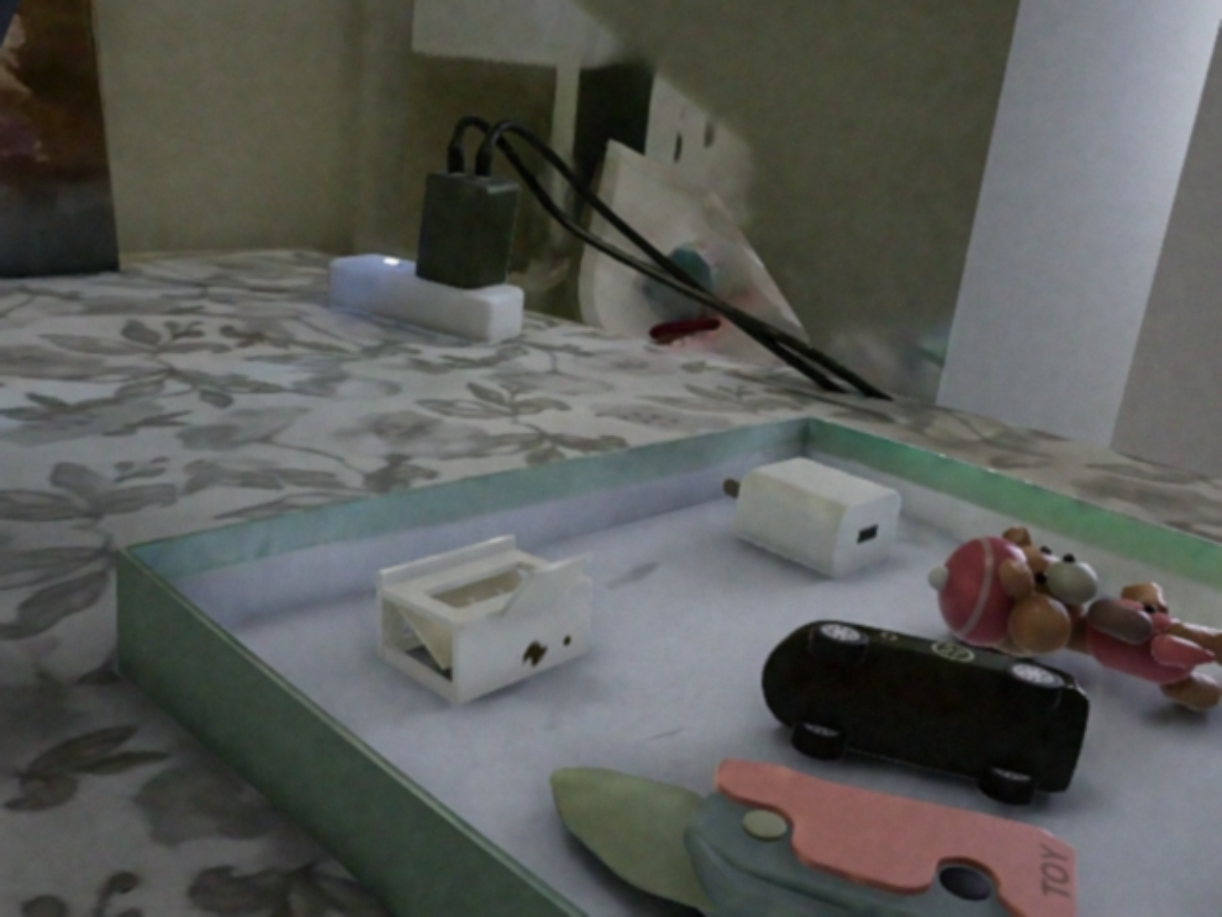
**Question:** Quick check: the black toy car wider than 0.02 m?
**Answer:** Yep.

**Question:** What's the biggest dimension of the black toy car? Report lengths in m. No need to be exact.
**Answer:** About 0.08 m.

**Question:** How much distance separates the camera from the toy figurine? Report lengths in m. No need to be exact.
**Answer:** About 0.30 m.

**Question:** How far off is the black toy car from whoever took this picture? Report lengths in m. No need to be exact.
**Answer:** About 0.27 m.

